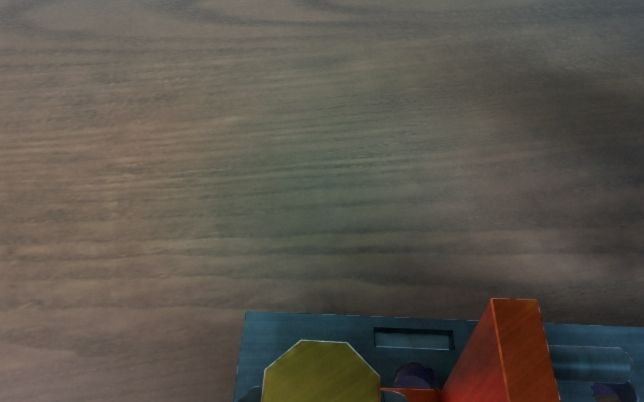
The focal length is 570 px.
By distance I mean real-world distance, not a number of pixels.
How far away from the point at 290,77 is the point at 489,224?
0.482ft

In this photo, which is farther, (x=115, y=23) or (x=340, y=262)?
(x=115, y=23)

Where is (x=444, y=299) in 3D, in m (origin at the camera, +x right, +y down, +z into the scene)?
(0.054, 0.044, 0.251)

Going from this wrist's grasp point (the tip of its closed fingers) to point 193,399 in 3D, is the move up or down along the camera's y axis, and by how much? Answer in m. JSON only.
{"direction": "down", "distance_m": 0.042}

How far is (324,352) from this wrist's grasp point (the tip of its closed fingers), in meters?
0.019

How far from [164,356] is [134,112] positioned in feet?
0.490

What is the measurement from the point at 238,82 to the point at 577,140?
0.196m

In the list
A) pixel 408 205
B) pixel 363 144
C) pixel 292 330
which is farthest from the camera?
pixel 363 144

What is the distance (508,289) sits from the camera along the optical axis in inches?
10.02

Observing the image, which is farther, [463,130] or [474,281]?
[463,130]

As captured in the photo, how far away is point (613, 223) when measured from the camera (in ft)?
0.914

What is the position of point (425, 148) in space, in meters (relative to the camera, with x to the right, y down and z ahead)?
(0.056, -0.029, 0.307)

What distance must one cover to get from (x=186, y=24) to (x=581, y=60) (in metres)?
0.254

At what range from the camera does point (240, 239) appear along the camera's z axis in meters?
0.268

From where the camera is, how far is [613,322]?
0.246 meters

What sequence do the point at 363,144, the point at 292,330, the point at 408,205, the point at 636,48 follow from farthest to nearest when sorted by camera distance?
the point at 636,48, the point at 363,144, the point at 408,205, the point at 292,330

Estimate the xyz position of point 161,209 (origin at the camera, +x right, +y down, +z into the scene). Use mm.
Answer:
(-79, 4, 278)

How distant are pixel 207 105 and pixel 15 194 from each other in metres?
0.110

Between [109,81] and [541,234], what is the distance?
10.06 inches

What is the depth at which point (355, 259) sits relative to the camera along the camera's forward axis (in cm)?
26.3

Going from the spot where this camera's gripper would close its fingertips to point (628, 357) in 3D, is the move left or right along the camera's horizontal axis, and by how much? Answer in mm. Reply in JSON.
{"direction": "right", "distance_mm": 52}

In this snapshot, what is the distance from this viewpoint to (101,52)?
0.351m

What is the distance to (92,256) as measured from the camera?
26.1 cm

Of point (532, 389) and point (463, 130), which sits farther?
point (463, 130)

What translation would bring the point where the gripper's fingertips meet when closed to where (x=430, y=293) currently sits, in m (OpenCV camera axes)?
(0.049, 0.006, 0.163)

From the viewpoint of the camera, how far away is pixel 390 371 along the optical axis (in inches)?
5.48

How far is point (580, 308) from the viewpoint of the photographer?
0.819 feet
